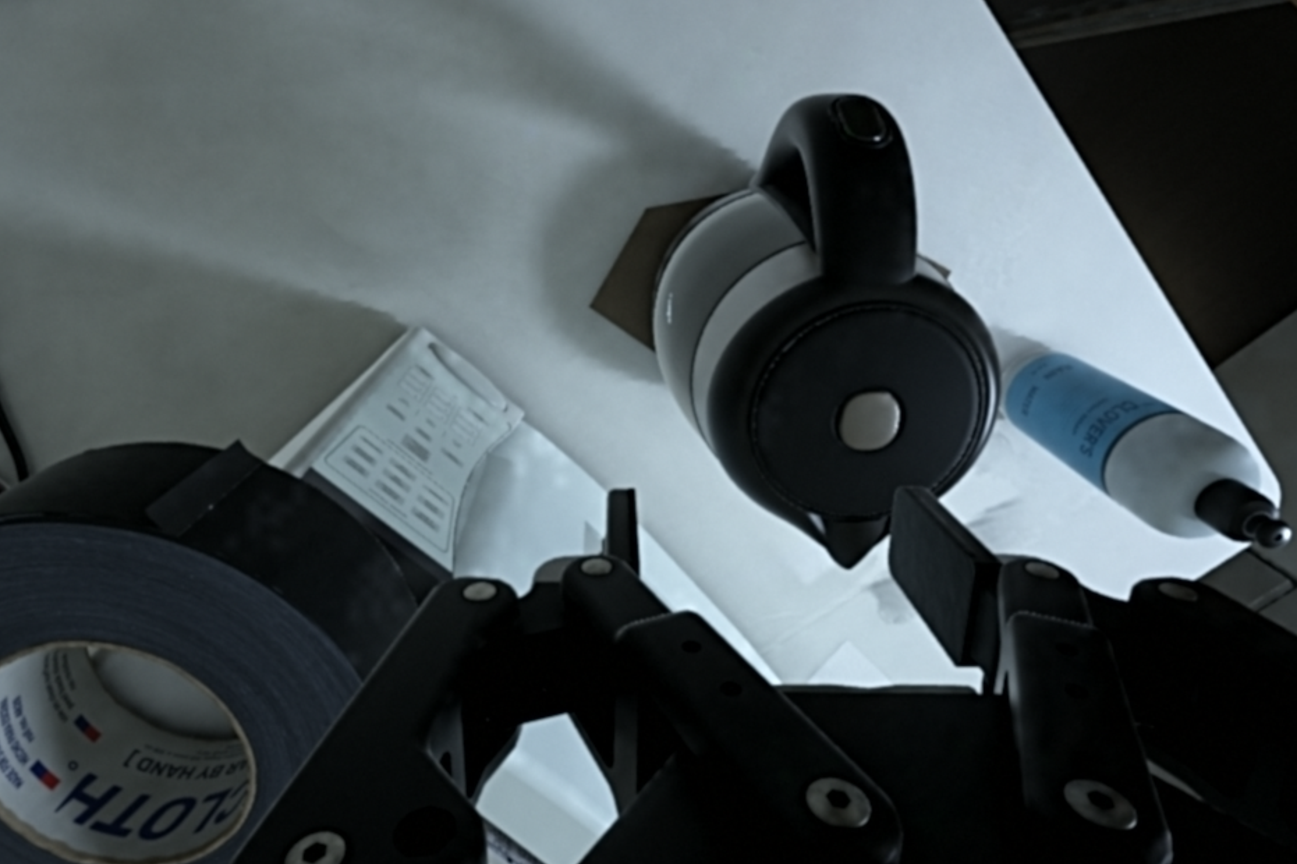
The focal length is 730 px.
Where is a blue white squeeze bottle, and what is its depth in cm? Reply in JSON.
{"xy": [1166, 477], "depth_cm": 38.7}
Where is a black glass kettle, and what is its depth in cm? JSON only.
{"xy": [785, 286], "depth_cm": 31.6}
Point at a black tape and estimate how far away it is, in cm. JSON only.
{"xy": [105, 832], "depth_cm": 22.1}
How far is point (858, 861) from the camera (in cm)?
6.5
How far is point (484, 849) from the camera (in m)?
0.07
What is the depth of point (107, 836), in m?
0.22
